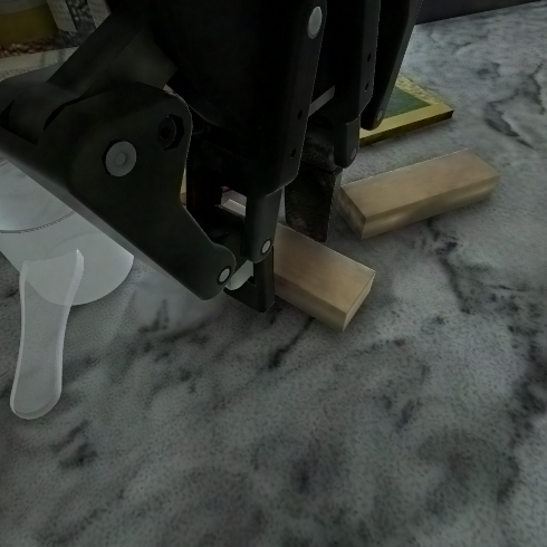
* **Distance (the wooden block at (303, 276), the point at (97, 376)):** 8.6 centimeters
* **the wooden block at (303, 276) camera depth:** 15.0 centimeters
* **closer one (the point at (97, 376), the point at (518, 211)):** the point at (97, 376)
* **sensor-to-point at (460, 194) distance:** 18.5 centimeters
